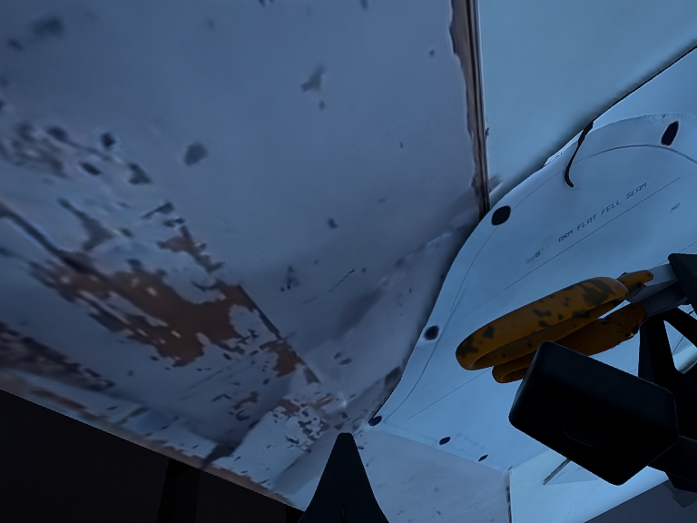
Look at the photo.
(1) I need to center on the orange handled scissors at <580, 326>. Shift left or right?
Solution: right
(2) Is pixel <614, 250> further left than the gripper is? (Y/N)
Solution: N.
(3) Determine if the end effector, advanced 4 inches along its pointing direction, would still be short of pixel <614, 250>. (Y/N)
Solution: Y.
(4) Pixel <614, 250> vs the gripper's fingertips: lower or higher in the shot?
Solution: Higher.
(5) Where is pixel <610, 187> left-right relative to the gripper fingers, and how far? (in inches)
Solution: 7.5 right
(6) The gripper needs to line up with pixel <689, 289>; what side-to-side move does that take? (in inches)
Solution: 6.8 right
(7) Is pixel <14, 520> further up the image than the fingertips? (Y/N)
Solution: N.
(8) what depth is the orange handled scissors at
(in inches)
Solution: 6.2
